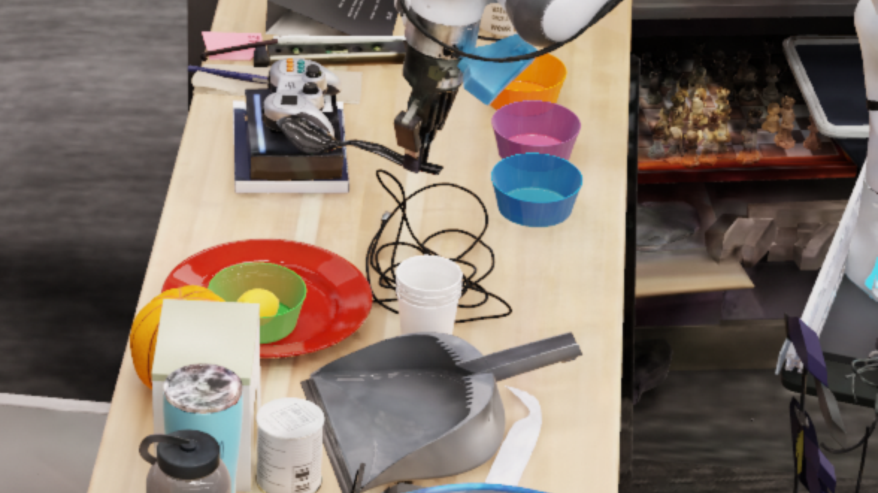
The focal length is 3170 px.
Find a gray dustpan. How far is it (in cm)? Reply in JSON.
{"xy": [429, 422], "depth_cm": 369.4}
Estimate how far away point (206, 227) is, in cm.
405.8
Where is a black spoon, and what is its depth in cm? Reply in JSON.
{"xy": [312, 145], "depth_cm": 390.6}
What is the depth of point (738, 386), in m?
5.482
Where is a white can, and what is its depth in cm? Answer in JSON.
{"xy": [288, 425], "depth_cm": 354.8}
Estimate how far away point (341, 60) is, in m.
4.421
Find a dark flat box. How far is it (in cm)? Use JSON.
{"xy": [344, 183], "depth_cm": 412.9}
